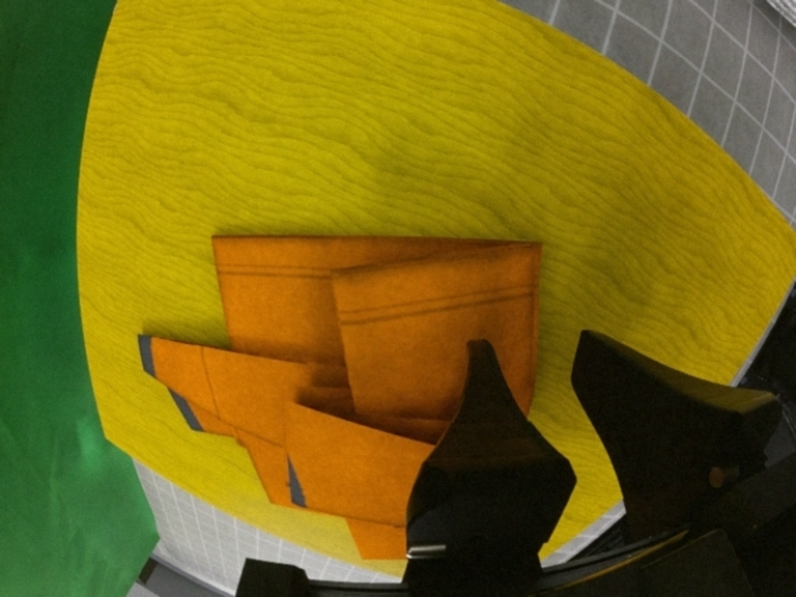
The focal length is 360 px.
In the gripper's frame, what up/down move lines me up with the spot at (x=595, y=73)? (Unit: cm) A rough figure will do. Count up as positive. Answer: 10
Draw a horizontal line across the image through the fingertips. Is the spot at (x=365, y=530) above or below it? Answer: below
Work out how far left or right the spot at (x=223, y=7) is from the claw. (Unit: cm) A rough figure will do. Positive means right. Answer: -13
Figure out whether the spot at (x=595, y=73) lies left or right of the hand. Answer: right
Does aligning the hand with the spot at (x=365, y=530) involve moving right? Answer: no
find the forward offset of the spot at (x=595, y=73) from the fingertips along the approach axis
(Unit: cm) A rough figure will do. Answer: 4
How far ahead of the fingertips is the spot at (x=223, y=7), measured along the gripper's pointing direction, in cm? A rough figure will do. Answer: 6
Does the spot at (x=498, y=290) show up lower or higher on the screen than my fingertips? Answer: higher
